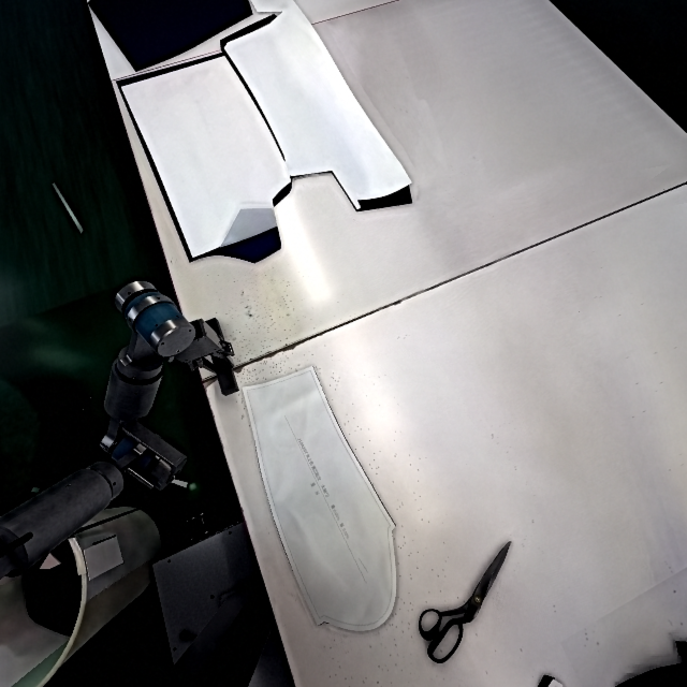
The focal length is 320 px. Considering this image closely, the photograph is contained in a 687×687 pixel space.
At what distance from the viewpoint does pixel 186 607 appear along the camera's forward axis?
1.140 metres

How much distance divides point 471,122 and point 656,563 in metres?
1.394

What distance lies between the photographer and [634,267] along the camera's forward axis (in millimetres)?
986

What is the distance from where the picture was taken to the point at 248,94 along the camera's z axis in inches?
47.90

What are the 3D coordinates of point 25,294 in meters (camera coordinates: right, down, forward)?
(-1.851, -0.284, 1.888)

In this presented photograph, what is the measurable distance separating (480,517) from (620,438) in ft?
1.390

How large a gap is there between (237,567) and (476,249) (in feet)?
4.495

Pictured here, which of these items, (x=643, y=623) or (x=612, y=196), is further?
(x=612, y=196)

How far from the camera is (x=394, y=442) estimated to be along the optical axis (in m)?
0.827

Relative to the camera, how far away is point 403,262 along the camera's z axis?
0.994 m

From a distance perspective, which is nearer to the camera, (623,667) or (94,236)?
(623,667)

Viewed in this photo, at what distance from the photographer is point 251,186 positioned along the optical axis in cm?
108.1

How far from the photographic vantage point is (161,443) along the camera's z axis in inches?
23.63

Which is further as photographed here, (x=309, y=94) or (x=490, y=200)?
(x=309, y=94)

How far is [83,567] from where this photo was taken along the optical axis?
0.991 metres

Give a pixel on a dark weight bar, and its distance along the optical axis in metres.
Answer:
(228, 382), 0.790 metres

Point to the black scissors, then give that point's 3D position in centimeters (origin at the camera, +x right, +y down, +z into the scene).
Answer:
(471, 611), at (27.7, 57.9, 70.2)

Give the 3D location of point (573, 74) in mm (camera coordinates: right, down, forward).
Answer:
(890, -1039, 1255)

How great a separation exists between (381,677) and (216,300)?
38.70 inches
